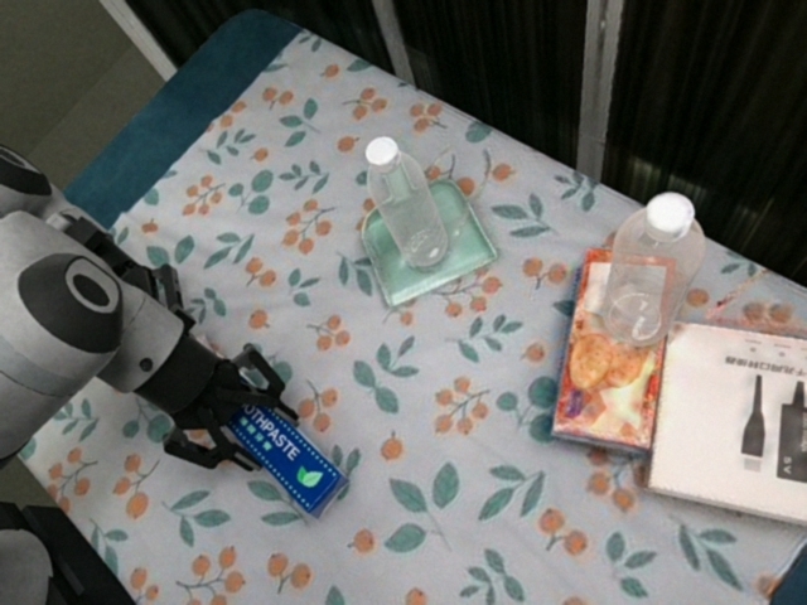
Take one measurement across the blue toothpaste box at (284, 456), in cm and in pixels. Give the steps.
Physical size ≈ 5.3 cm
Endpoints: (269, 472), (306, 436)
Size in pixels = √((306 − 269)² + (472 − 436)²) = 52 px
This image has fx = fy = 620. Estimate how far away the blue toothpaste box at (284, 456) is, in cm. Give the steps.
Distance from the camera = focal length × physical size ÷ size in pixels = 620 × 5.3 ÷ 52 = 63.2 cm
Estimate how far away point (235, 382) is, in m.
0.636
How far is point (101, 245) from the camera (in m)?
0.747
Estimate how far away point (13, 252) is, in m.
0.480
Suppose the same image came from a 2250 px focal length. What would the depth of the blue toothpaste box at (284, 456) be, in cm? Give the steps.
Distance from the camera = focal length × physical size ÷ size in pixels = 2250 × 5.3 ÷ 52 = 229.3 cm
